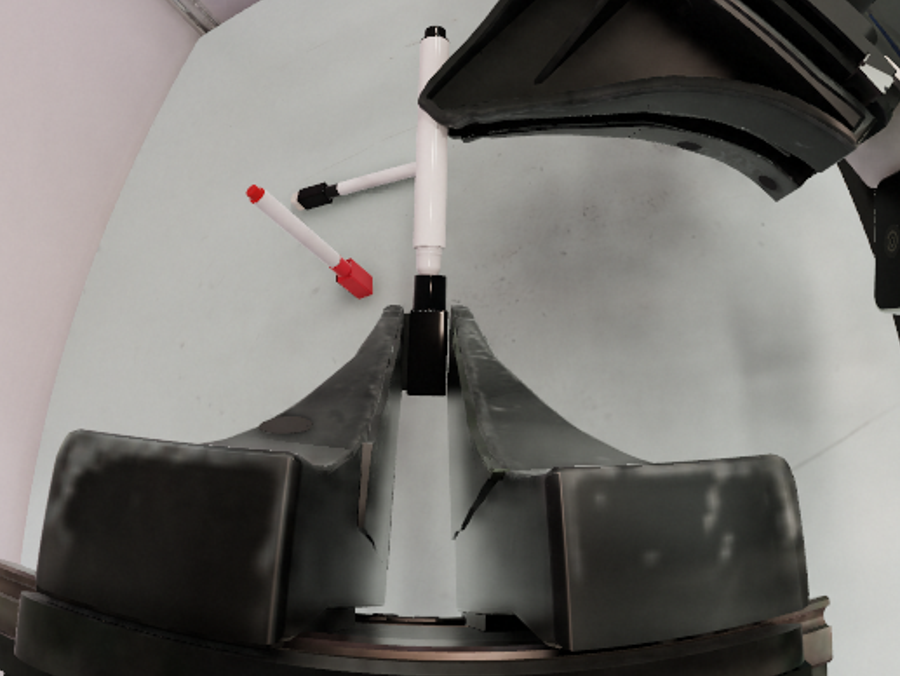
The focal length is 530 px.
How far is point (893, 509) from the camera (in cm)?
14.5
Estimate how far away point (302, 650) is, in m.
0.03
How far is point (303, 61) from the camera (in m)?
0.50
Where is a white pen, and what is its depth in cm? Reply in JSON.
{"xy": [429, 190], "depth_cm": 14.5}
